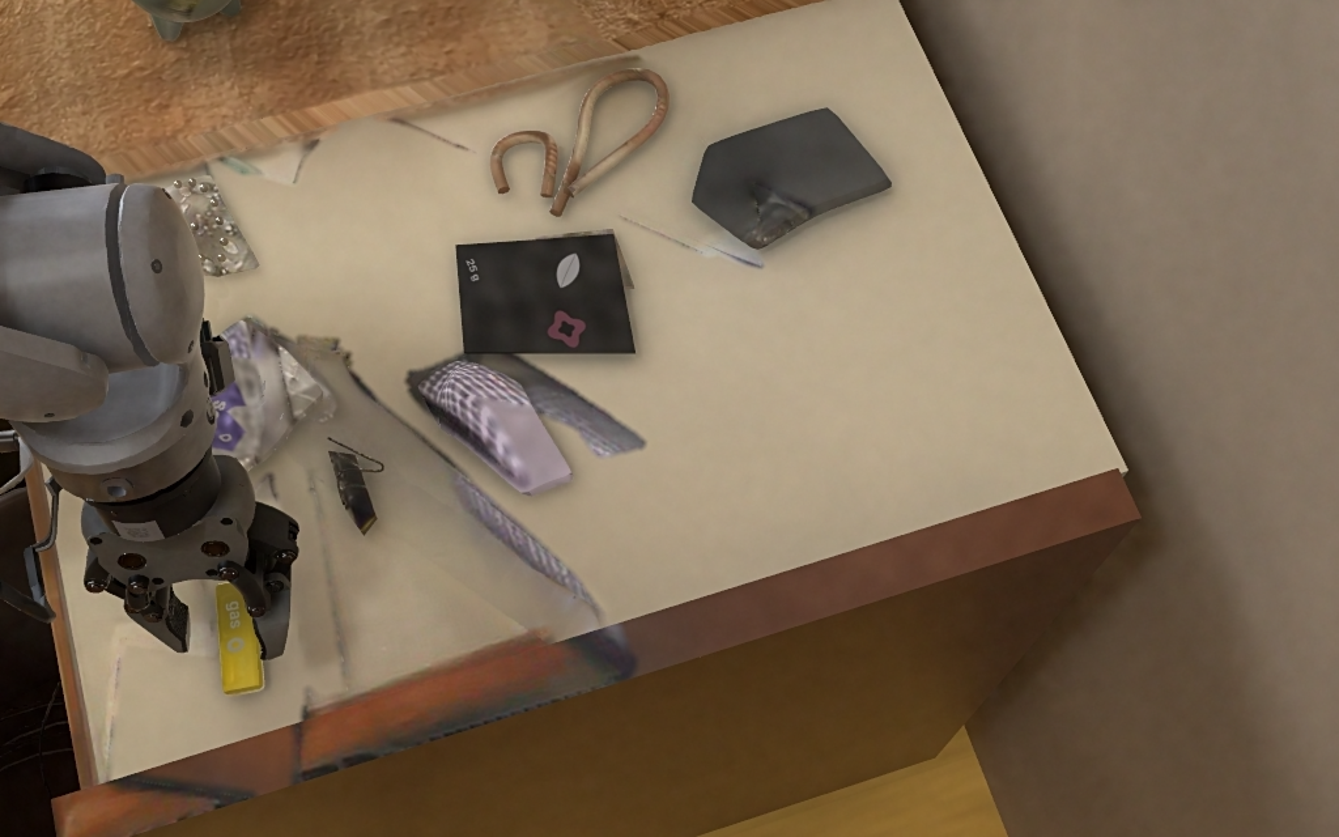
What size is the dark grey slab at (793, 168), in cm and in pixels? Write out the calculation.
Physical span ≈ 10.8 cm
Opposite edges: (703, 211), (857, 139)
Span in pixels = sqrt((857 - 703)^2 + (211 - 139)^2) = 170 px
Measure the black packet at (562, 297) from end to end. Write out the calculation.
Physical span ≈ 9.8 cm
Opposite edges: (460, 305), (624, 293)
Span in pixels = sqrt((624 - 460)^2 + (305 - 293)^2) = 164 px
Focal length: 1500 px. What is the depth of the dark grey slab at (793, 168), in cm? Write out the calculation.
Distance = focal length * physical span / span in pixels = 1500 * 10.8 / 170 = 95.3 cm
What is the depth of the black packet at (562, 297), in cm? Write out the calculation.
Distance = focal length * physical span / span in pixels = 1500 * 9.8 / 164 = 89.6 cm
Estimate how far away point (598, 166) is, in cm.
91.8
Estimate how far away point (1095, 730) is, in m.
1.134
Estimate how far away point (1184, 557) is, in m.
0.889
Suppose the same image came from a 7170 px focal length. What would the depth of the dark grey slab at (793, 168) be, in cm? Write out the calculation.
Distance = focal length * physical span / span in pixels = 7170 * 10.8 / 170 = 455.5 cm
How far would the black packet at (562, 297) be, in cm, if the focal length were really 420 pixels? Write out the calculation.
Distance = focal length * physical span / span in pixels = 420 * 9.8 / 164 = 25.1 cm
